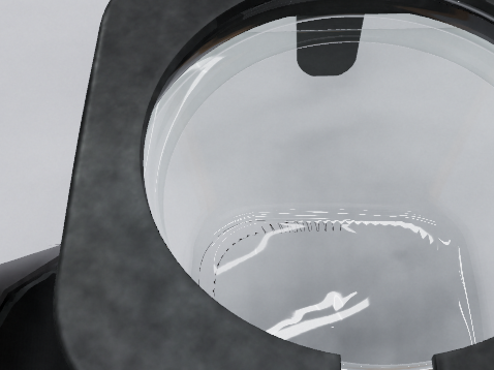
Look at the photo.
### I'm aiming for the point at column 264, row 0: left or right from here?
left

### Along the line the hand is pointing, how far ahead of the fingertips does the point at column 264, row 0 lie? In centimetres, please. Leave out the unit.
0.9

### For the point at column 264, row 0, give the up-or-down offset from the gripper's boresight in the wrist image. In centimetres, please.
up 3.7

